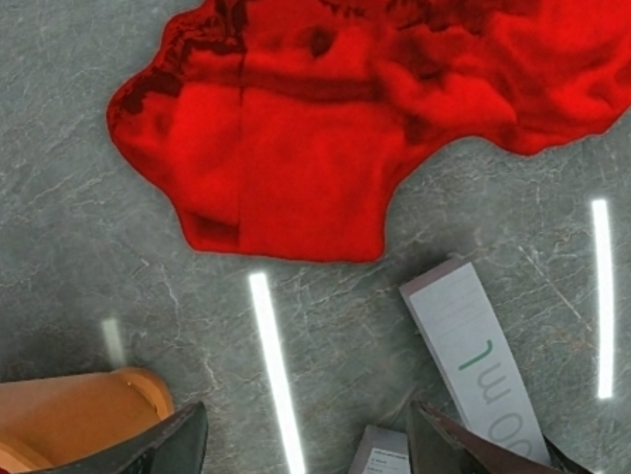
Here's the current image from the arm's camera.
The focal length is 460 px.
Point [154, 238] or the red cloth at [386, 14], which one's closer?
the red cloth at [386, 14]
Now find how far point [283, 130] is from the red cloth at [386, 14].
3.5 inches
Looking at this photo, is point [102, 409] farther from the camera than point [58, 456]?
yes
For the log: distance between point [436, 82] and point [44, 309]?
12.3 inches
